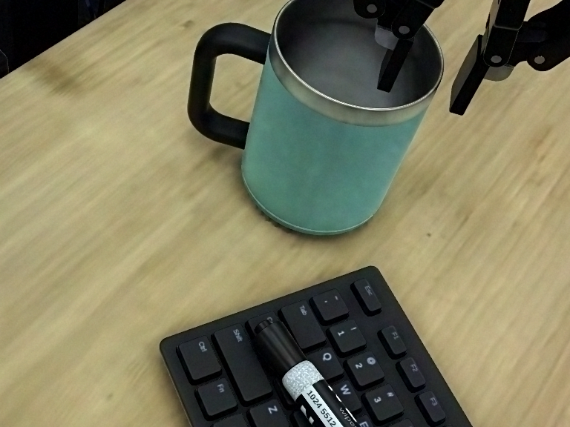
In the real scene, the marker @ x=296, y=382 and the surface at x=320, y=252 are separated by 110 millimeters, point to point.
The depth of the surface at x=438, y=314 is 450 millimeters.
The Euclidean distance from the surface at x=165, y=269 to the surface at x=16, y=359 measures 90 millimeters.
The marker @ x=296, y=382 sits 366 millimeters from the camera.
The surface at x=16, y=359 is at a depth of 388 millimeters.
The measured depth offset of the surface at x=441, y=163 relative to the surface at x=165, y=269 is 86 millimeters.
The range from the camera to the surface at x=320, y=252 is 459 millimeters.
